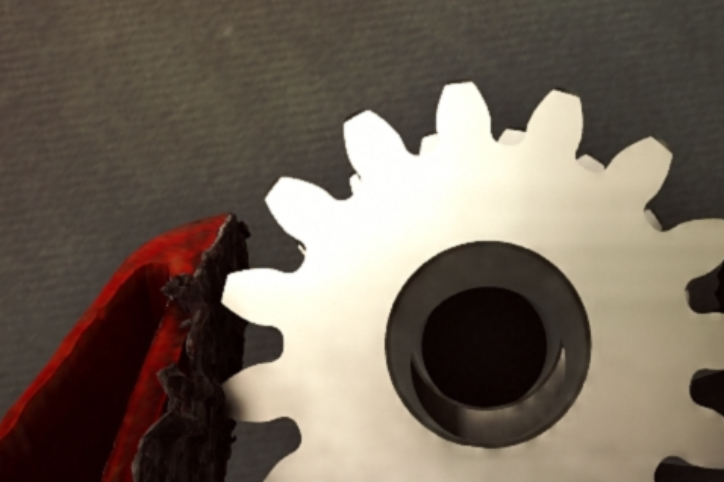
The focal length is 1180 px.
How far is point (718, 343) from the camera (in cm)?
9.0
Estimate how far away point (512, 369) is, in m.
0.142
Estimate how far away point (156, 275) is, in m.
0.096
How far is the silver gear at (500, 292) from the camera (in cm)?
9.1
